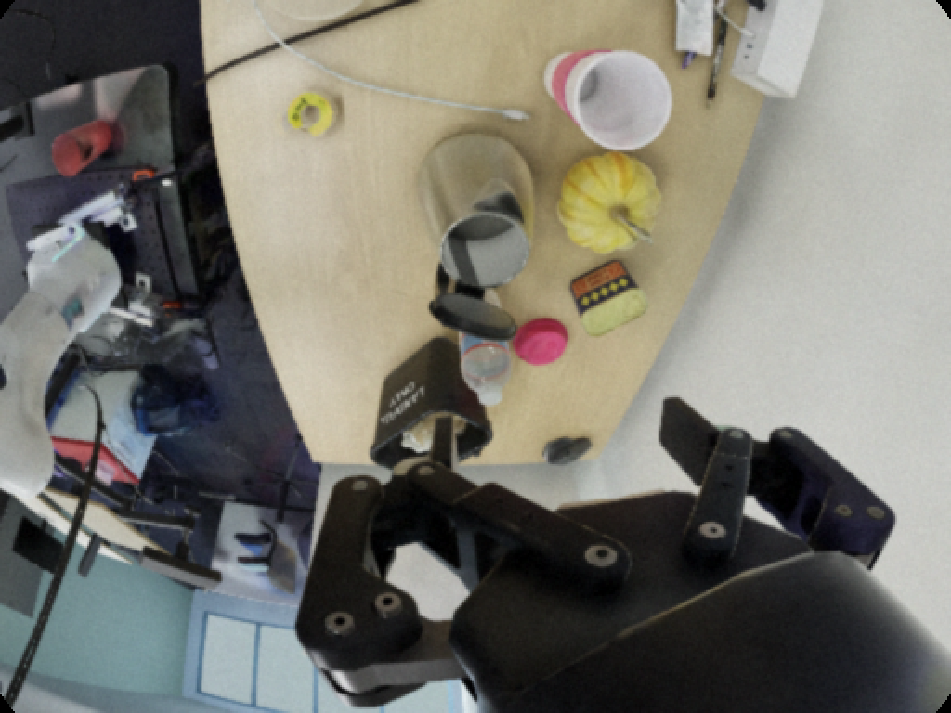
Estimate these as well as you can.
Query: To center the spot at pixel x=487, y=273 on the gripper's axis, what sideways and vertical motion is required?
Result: Left: 0.6in and up: 1.6in.
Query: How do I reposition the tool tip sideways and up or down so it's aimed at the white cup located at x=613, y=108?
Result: Right: 4.5in and up: 8.9in.
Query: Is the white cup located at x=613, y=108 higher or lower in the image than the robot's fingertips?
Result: Higher.
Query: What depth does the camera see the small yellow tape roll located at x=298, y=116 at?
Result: 14.6in.
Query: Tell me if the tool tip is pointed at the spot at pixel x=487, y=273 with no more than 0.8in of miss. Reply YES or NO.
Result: NO.
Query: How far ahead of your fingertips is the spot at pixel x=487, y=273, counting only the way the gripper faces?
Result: 10.2in.
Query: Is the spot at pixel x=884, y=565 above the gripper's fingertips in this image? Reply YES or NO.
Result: NO.
